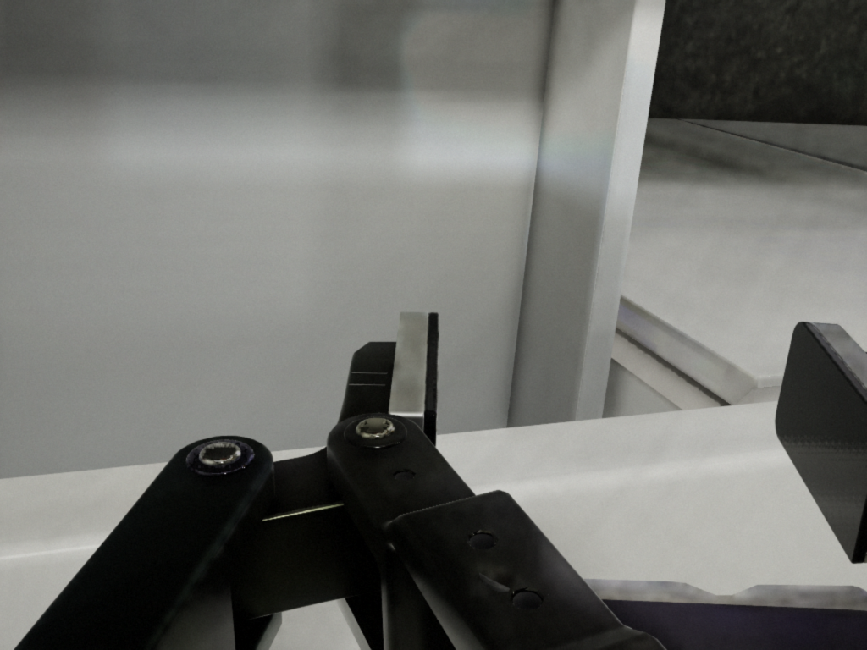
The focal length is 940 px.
The side offset from the fingertips to pixel (434, 6) works out to 3.6 centimetres left.
From where the picture was taken, pixel (434, 6) is about 40.7 centimetres away.
The left/right gap between the gripper fingers and pixel (828, 286) measures 17.4 centimetres right.
The sideways correction needed to align the end effector with pixel (471, 126) is 1.9 centimetres left.
Ignoring sideways offset, pixel (471, 126) is ahead of the fingertips along the gripper's axis by 28.3 centimetres.
In the gripper's frame, pixel (434, 6) sits relative to its pointing line, up or down, at 3.4 centimetres up.
